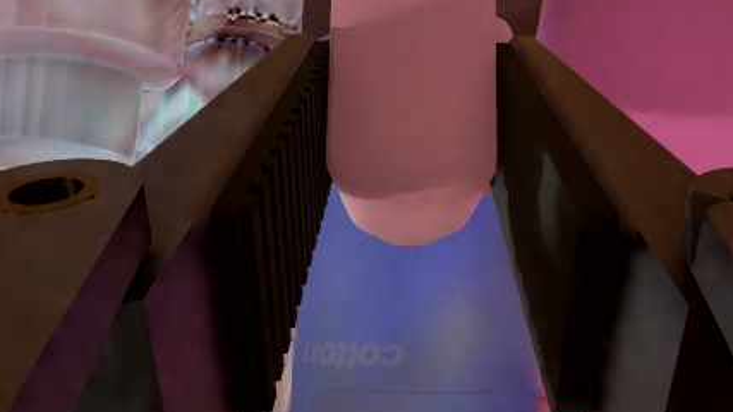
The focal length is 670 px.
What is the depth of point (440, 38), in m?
0.095
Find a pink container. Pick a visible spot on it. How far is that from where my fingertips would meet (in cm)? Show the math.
Where the fingertips would meet: at (411, 104), depth: about 10.9 cm
Pink container: at (443, 59), depth: about 9.4 cm
Forward = object depth - fingertip depth = 9.4 - 10.9 = -1.5 cm
Right of the fingertips: about 0.4 cm
Down from the fingertips: about -0.4 cm
Straight-line distance = sqrt(forward^2 + right^2 + down^2) = sqrt((-1.5)^2 + 0.4^2 + (-0.4)^2) = 1.6 cm
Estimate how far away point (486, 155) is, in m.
0.094
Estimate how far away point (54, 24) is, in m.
0.093
